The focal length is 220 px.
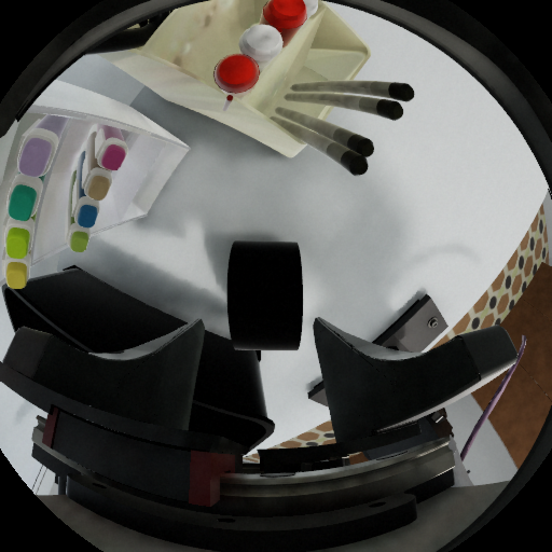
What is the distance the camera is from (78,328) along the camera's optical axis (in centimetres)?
13.1

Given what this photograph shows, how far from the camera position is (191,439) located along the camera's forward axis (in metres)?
0.021

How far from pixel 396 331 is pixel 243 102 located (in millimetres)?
265

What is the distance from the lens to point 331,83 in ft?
0.303

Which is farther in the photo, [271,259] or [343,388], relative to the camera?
[271,259]

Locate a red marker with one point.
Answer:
(236, 82)

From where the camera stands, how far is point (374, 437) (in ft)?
0.191

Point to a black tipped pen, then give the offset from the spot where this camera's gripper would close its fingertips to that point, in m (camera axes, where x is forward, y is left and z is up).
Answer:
(389, 91), offset (-0.078, -0.058, 0.101)

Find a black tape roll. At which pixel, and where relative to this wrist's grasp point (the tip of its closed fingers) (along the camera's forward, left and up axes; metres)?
(276,307), offset (0.001, -0.012, 0.006)

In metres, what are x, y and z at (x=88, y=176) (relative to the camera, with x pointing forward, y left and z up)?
(0.073, 0.089, 0.048)

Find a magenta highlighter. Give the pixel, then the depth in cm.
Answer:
[112,148], 6.9 cm

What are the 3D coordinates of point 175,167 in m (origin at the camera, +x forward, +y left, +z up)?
(0.171, 0.090, 0.097)

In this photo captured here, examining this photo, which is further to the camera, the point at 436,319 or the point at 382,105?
the point at 436,319

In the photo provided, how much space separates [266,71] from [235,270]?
118 mm

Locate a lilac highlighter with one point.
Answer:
(47, 166)

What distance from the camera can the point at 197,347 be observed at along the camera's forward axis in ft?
0.417

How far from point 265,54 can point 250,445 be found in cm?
28.1

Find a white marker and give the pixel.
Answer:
(257,43)

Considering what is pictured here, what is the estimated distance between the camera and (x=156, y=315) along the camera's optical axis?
213mm

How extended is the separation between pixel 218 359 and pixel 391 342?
0.665ft

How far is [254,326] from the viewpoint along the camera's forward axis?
0.467 feet

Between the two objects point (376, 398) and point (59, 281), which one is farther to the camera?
point (59, 281)

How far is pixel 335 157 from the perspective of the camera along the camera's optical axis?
0.255ft
